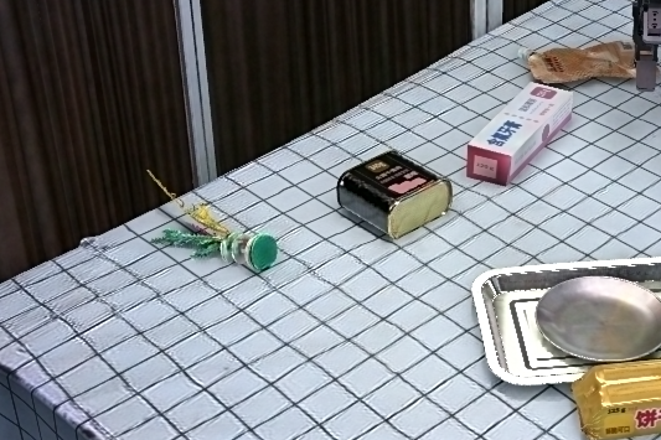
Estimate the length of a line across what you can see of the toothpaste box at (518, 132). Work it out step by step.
Actual size ≈ 6.8 cm
Opposite edges: (498, 113), (538, 152)
Size in the image = √((538 − 498)² + (152 − 113)²) = 56 px
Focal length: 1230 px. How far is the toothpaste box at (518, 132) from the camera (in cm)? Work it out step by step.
Distance = focal length × actual size / size in the image = 1230 × 6.8 / 56 = 149.4 cm
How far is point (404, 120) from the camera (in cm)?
155.7
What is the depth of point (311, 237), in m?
1.34
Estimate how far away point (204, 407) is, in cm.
111.6
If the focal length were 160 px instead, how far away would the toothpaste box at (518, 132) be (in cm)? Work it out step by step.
Distance = focal length × actual size / size in the image = 160 × 6.8 / 56 = 19.4 cm
